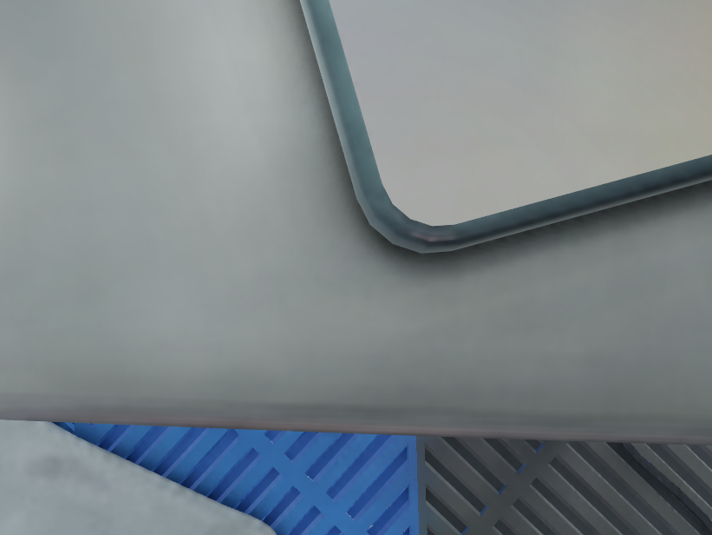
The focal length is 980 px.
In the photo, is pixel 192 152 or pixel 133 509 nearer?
pixel 192 152

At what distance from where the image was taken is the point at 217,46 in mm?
153

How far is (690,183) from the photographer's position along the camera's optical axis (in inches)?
5.60

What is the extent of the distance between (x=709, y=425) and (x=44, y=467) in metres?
0.472

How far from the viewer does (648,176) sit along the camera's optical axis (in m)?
0.136

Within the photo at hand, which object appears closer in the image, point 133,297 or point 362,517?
point 133,297

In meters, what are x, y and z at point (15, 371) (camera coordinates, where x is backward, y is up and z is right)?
(-0.143, -0.016, -0.051)

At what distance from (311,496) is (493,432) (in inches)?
18.10

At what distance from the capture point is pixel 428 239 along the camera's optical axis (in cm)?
13.4

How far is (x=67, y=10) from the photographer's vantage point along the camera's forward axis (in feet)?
0.506

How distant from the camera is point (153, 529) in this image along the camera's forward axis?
0.554 meters

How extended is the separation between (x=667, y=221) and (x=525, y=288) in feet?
0.076

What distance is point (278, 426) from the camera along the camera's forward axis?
5.65 inches

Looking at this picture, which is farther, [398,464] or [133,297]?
[398,464]

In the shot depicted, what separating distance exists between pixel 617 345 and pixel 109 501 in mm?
462

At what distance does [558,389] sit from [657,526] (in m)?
0.530

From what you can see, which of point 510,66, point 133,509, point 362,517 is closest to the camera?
point 510,66

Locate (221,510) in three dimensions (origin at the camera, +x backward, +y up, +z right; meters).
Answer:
(-0.563, -0.140, -0.078)

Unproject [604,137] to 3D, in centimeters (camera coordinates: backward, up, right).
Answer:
(-13.6, 1.8, 3.4)

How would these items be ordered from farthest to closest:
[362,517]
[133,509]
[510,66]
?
[362,517]
[133,509]
[510,66]

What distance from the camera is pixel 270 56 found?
0.152 meters

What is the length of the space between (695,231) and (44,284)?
0.320 feet

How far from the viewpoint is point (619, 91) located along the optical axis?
0.448 ft
